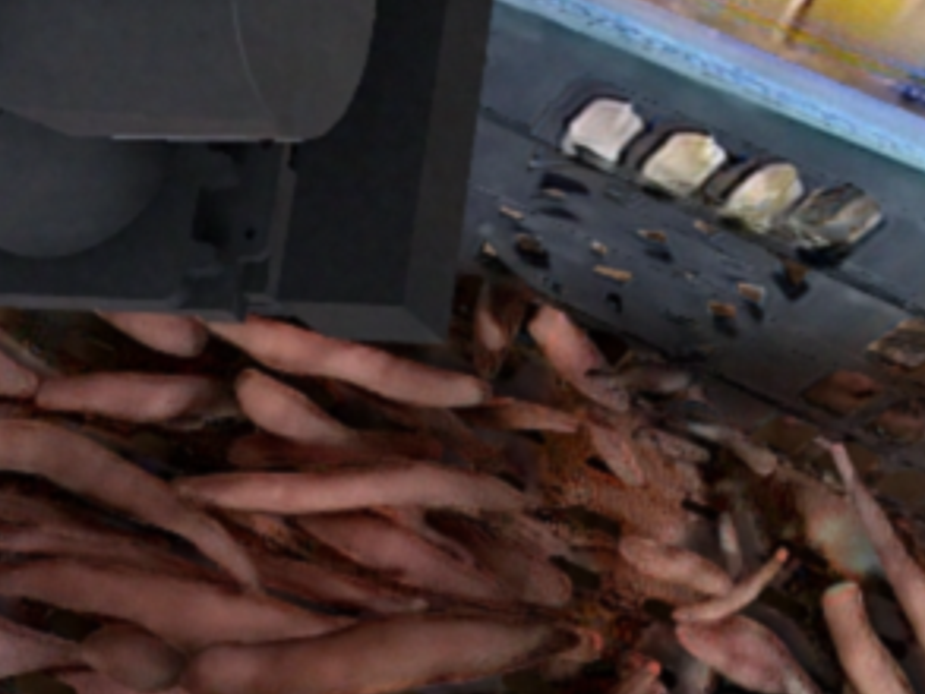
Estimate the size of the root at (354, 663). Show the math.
True size ≈ 12.8 cm
Edge pixels: (183, 689), (568, 631)
Size in the image = √((568 − 183)² + (689 − 631)²) = 389 px
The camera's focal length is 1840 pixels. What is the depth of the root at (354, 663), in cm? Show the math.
Depth = focal length × true size ÷ size in the image = 1840 × 12.8 ÷ 389 = 60.5 cm
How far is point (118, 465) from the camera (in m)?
0.639
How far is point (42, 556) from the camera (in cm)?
67.0
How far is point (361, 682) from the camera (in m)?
0.593
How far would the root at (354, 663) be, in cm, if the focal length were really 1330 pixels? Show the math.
Depth = focal length × true size ÷ size in the image = 1330 × 12.8 ÷ 389 = 43.8 cm
